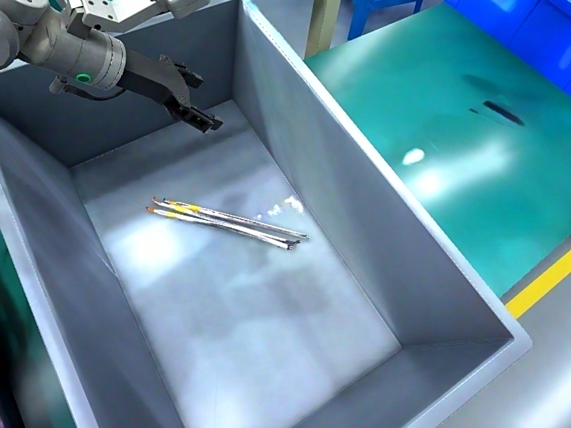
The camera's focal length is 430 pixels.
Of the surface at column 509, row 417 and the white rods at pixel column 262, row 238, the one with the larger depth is the surface at column 509, row 417.
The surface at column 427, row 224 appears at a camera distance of 496 millimetres.
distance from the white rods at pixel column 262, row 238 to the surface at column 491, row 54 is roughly 726 millimetres
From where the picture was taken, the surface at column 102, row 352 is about 469 millimetres away.
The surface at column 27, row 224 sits 480 millimetres from the camera.
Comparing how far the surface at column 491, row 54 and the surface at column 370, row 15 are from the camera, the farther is the surface at column 370, row 15.
